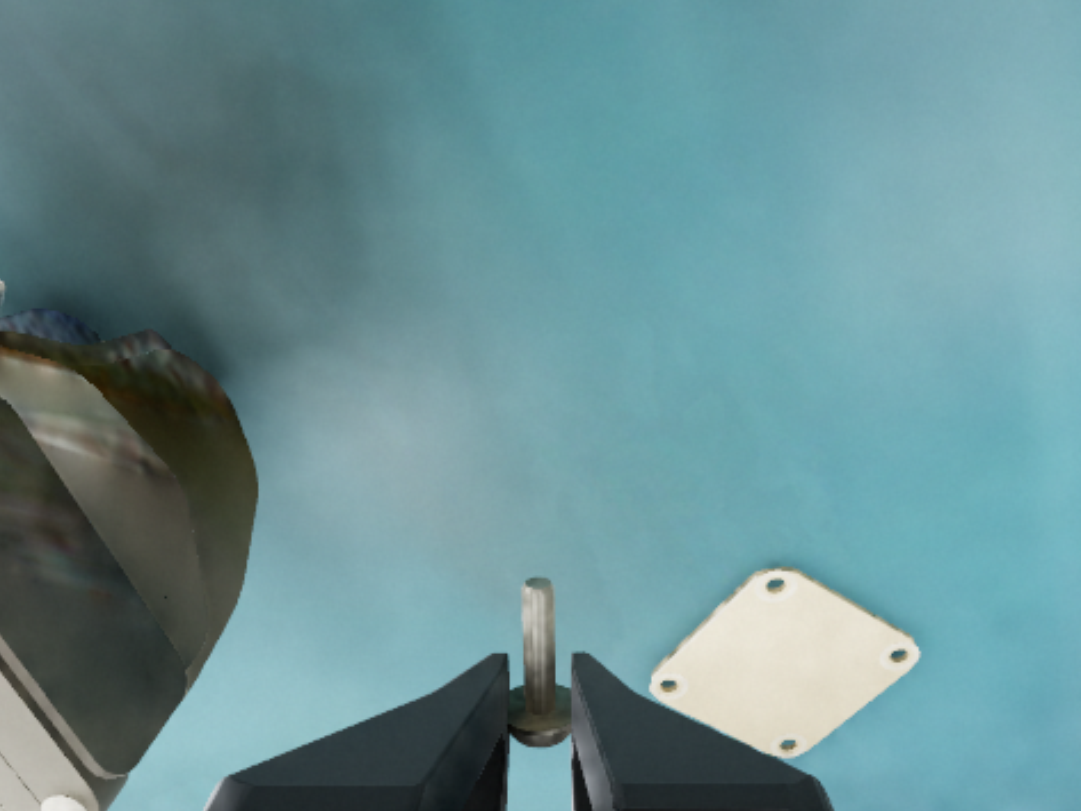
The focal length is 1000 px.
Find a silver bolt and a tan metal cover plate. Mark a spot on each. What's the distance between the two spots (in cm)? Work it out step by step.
Silver bolt: at (535, 709), depth ≈ 15.8 cm
Tan metal cover plate: at (764, 645), depth ≈ 33.0 cm
Difference across the image ≈ 7.0 cm
Depth difference = 33.0 - 15.8 = 17.2 cm
Straight-line distance = √(difference across the image² + depth difference²) = √(7.0² + 17.2²) = 18.6 cm
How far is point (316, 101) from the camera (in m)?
0.228
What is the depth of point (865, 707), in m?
0.354
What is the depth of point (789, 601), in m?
0.318
